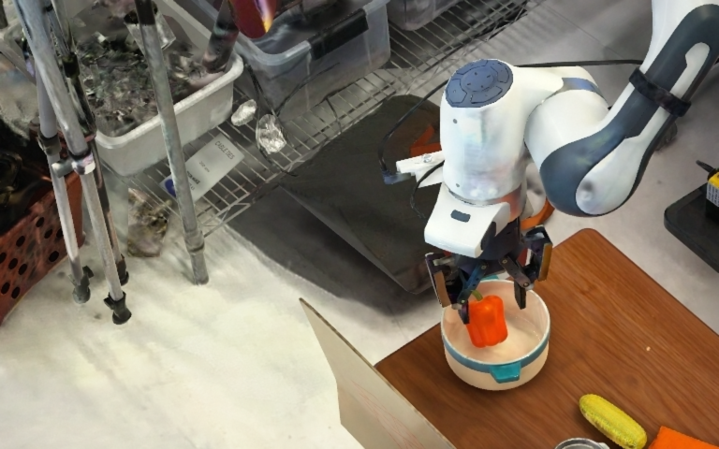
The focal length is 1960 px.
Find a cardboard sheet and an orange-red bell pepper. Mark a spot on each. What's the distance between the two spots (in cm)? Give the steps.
Cardboard sheet: at (381, 410), depth ≈ 220.4 cm
Orange-red bell pepper: at (485, 316), depth ≈ 224.8 cm
Gap in the image plane ≈ 15.8 cm
Depth gap = 224.8 − 220.4 = 4.4 cm
Total distance = √(gap in the image plane² + depth gap²) = √(15.8² + 4.4²) = 16.4 cm
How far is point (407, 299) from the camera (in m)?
3.316
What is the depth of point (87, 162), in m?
2.988
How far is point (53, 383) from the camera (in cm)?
327.0
